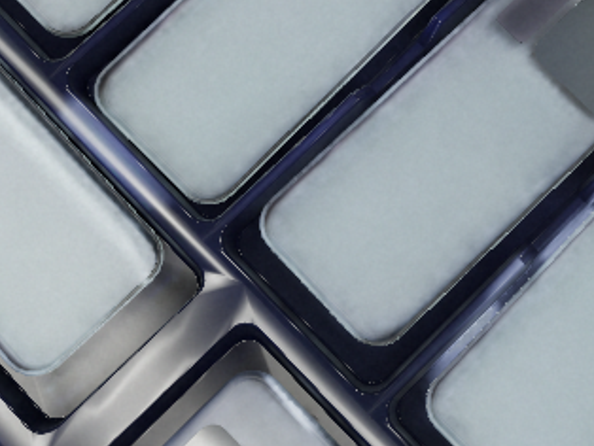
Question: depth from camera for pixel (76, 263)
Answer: about 33.8 centimetres

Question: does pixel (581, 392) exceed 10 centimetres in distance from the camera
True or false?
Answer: true

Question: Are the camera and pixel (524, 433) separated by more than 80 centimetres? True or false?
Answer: false

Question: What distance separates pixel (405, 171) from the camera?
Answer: about 33.4 centimetres

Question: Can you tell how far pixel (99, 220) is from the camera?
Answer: about 33.9 centimetres

